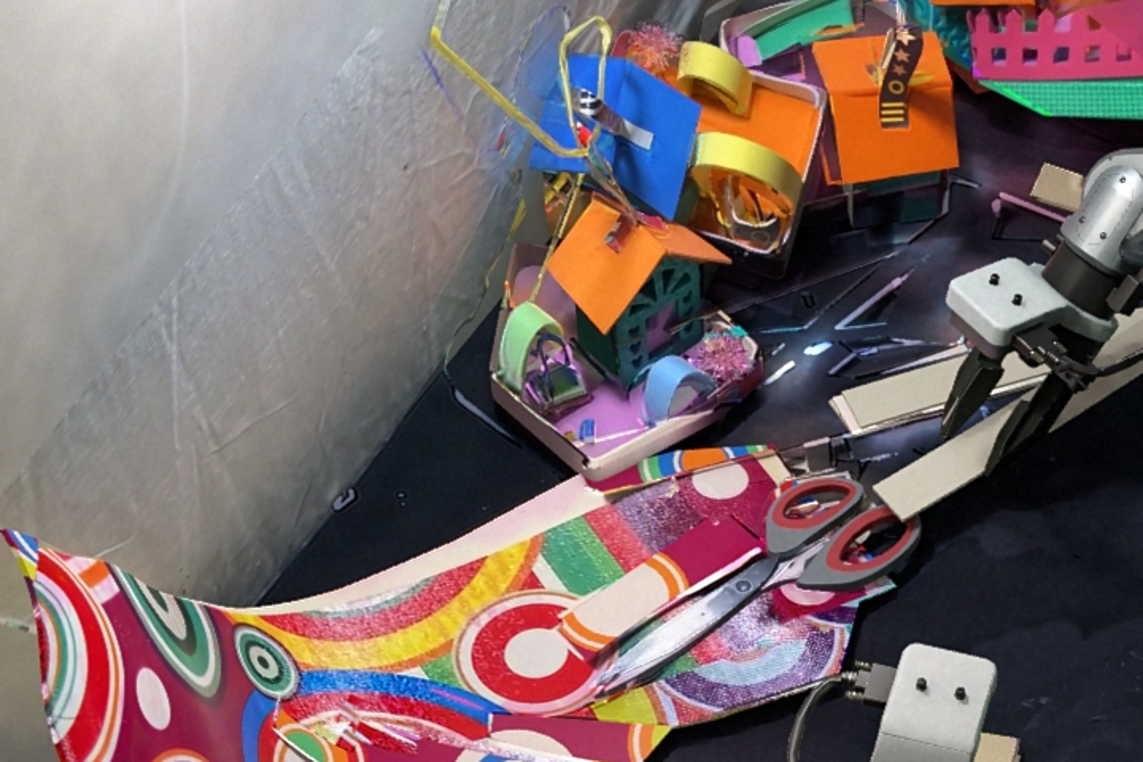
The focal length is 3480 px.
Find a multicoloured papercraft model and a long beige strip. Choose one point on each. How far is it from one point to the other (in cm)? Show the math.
Multicoloured papercraft model: at (654, 350), depth ≈ 211.8 cm
Long beige strip: at (908, 396), depth ≈ 213.6 cm
Difference in the image plane ≈ 15.8 cm
Depth difference = 213.6 − 211.8 = 1.8 cm
Straight-line distance = √(difference in the image plane² + depth difference²) = √(15.8² + 1.8²) = 15.9 cm
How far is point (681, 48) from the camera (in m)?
2.239
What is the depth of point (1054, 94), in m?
2.247
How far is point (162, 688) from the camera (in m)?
1.747
